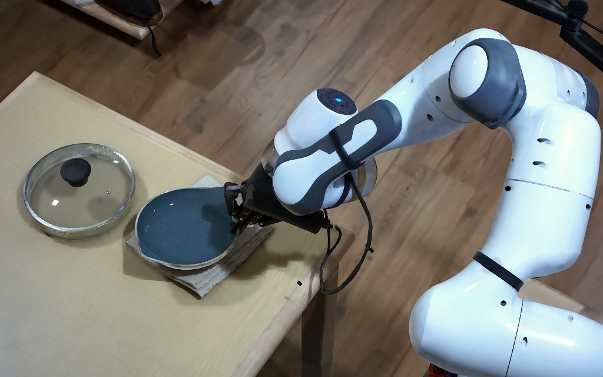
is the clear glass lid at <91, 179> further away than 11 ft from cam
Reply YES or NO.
NO
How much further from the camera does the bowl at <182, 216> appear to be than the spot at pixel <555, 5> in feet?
Something like 1.2 ft.
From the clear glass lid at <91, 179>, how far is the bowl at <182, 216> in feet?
0.6 ft or so.
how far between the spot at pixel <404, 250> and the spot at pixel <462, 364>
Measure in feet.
Just about 5.2 ft.
